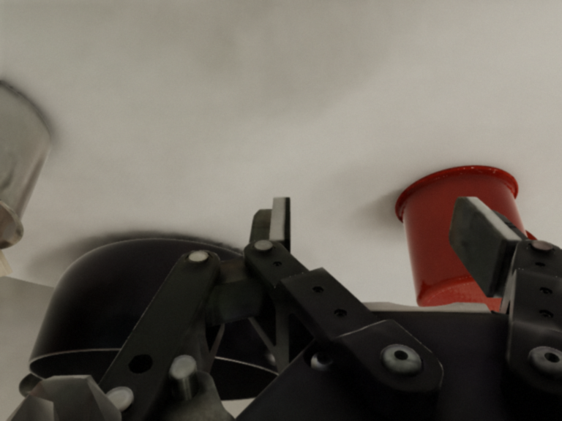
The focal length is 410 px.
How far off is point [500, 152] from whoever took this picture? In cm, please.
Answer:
27.4 cm
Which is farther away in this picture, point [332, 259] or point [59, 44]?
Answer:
Point [332, 259]
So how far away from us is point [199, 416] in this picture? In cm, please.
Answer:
7.8 cm
